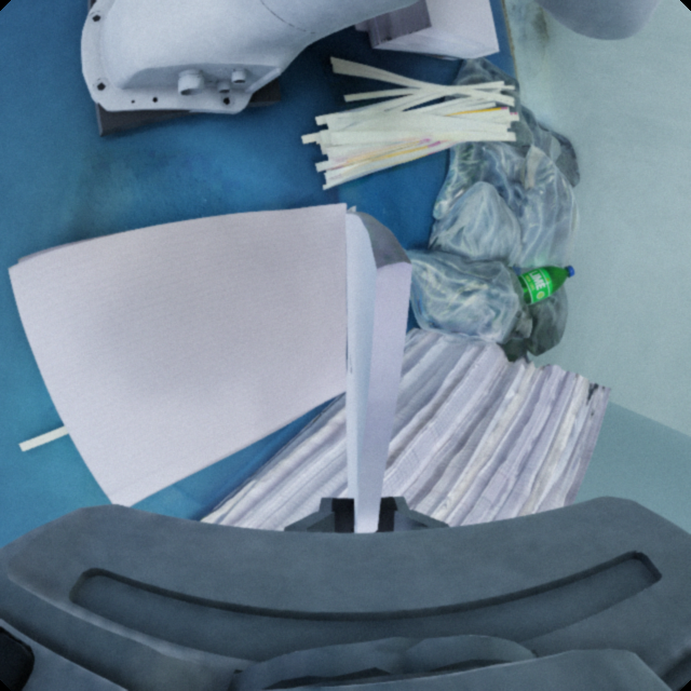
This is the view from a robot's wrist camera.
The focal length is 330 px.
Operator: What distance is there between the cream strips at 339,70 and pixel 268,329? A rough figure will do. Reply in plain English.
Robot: It's about 38 cm.
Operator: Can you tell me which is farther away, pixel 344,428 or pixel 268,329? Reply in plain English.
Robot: Farther: pixel 344,428
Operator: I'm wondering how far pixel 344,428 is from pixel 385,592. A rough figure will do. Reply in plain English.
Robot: I'd say 49 cm.
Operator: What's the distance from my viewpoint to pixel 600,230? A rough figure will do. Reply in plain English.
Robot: 90 cm.
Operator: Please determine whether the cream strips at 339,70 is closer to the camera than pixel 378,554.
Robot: no
